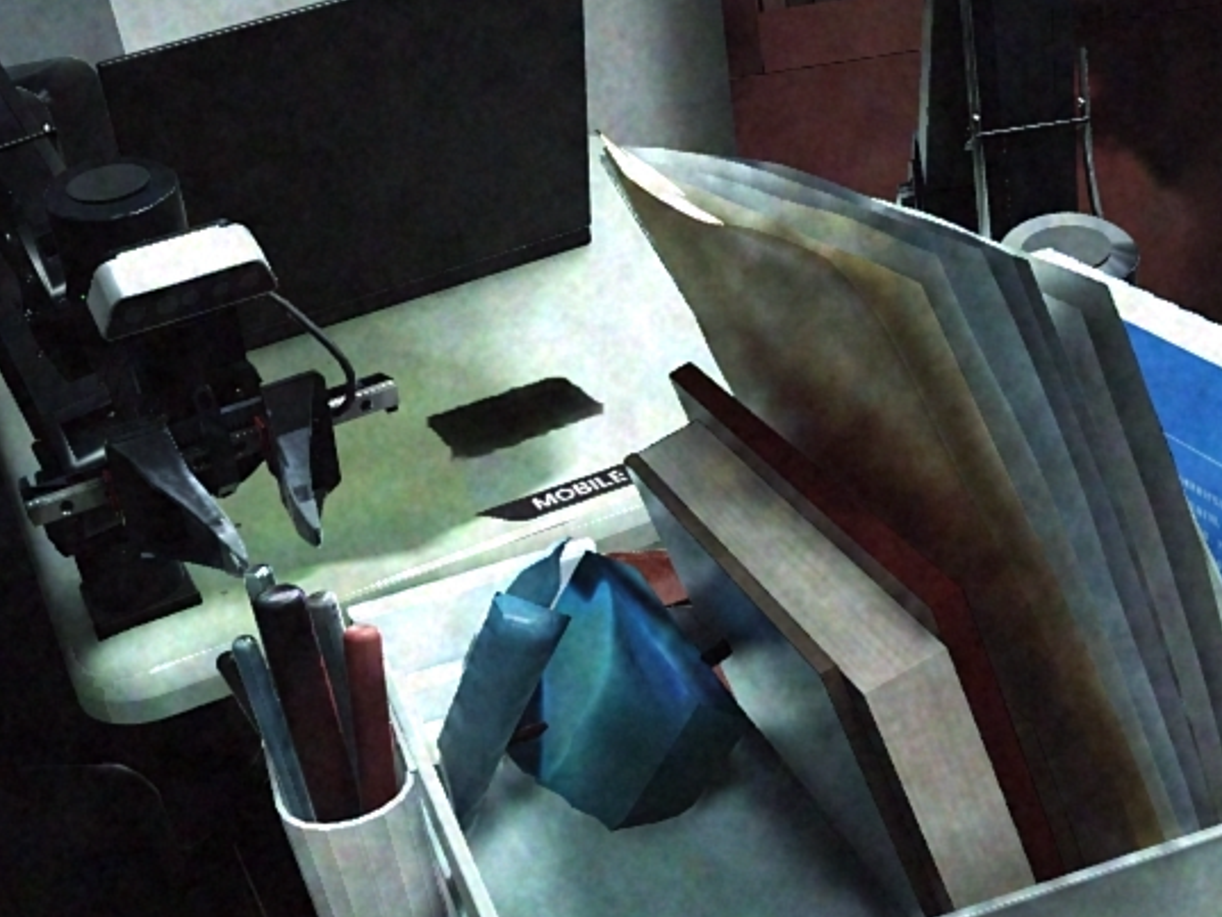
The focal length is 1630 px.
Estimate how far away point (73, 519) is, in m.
0.950
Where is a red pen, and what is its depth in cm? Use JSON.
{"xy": [372, 722], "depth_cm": 49.0}
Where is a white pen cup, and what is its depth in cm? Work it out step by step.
Position in the image: (378, 915)
Opposite edges: (318, 914), (438, 880)
Apparent size = sqrt((438 - 318)^2 + (914 - 880)^2) = 125 px
Real size ≈ 3.8 cm
Depth = focal length * real size / apparent size = 1630 * 3.8 / 125 = 49.6 cm
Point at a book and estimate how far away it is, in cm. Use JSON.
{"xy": [925, 740], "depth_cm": 39.8}
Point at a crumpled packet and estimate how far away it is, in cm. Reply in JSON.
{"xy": [617, 767], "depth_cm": 52.9}
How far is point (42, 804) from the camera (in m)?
1.505
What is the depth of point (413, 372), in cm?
125.5
